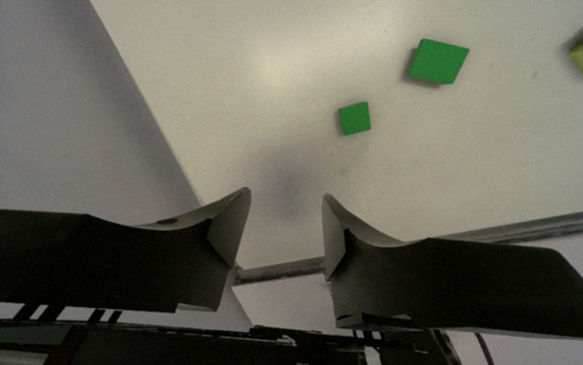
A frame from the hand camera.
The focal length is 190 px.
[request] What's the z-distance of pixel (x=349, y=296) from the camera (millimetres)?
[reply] roughly 83 mm
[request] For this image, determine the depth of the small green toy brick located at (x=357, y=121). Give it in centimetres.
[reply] roughly 22.7 cm
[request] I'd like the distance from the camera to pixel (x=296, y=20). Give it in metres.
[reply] roughly 0.213 m
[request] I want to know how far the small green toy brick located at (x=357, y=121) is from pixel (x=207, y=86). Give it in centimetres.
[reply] roughly 19.4 cm
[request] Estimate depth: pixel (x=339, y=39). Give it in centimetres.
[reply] roughly 21.7 cm
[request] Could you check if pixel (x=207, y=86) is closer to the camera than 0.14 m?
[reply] no
